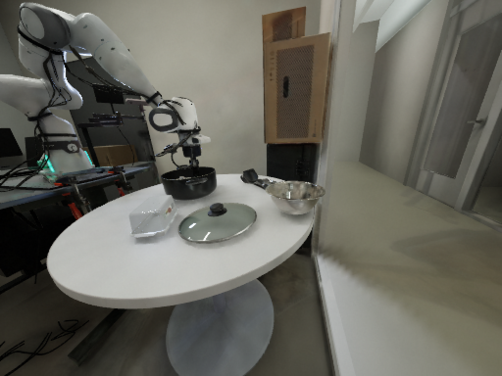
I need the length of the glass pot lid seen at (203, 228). 236 mm
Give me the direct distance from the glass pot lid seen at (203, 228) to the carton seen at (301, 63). 995 mm
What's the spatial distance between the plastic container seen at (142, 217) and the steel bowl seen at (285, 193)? 486 mm
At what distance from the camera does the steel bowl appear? 656 mm
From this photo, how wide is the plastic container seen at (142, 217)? 153 mm
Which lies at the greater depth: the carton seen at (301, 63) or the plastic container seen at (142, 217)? the carton
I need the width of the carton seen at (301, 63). 344 mm
